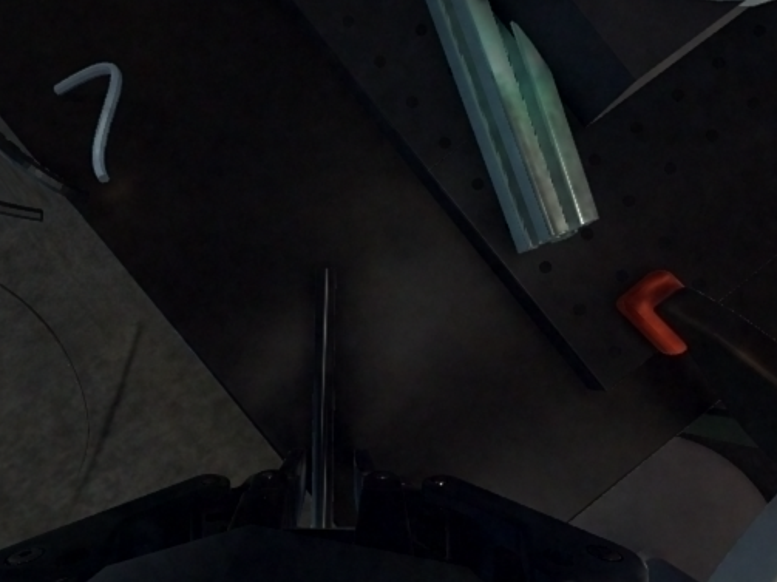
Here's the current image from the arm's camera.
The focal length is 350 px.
Q1. how much sideways and how much vertical for the gripper to target the point at (158, 54)
Give it in centimetres. Round it. Count left and up as positive.
A1. 9, 21

Q2. how much sideways and how much vertical for the gripper to target the point at (125, 215)
Give it in centimetres. Round it. Positive means left and up.
A2. 10, 12

Q3. depth of the point at (158, 54)
Give it in centimetres. Round it.
A3. 18

